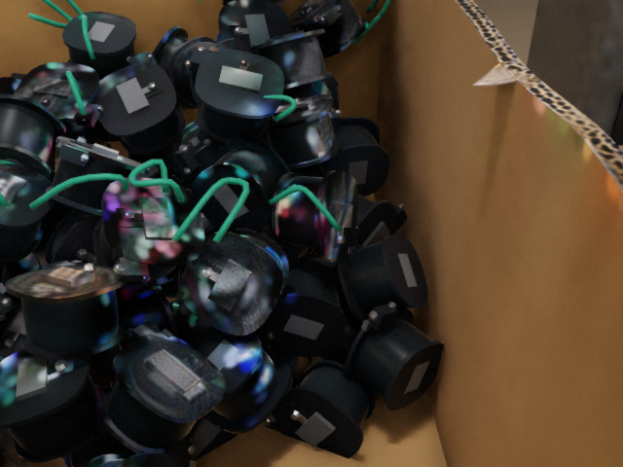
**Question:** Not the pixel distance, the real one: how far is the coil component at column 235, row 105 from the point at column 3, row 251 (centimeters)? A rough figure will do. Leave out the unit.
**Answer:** 10

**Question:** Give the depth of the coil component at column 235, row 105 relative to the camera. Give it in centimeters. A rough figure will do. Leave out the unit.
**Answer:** 29

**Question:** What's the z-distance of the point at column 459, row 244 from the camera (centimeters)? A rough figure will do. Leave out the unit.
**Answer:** 26

